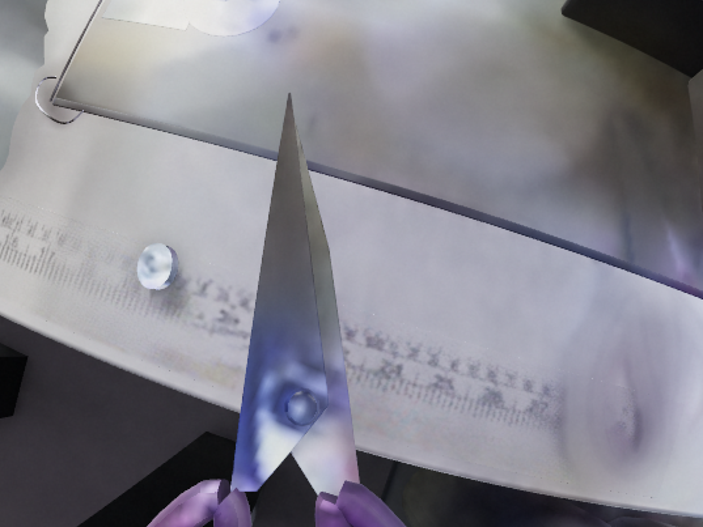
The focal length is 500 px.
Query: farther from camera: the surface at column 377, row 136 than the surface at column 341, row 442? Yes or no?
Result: yes
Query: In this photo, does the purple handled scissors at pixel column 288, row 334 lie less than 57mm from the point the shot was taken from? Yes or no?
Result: no
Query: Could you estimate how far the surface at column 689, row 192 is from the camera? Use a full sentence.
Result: The surface at column 689, row 192 sits 245mm from the camera.
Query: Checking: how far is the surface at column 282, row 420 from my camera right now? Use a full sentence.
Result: The picture puts the surface at column 282, row 420 at a depth of 105mm.
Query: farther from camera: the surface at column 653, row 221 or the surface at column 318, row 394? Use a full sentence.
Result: Between the surface at column 653, row 221 and the surface at column 318, row 394, the greater distance from the camera belongs to the surface at column 653, row 221.
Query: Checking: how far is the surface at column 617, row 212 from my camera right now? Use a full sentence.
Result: The surface at column 617, row 212 lies at roughly 239mm from the camera.
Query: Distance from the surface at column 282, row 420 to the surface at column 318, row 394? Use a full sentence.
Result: The distance from the surface at column 318, row 394 to the surface at column 282, row 420 is 10mm.
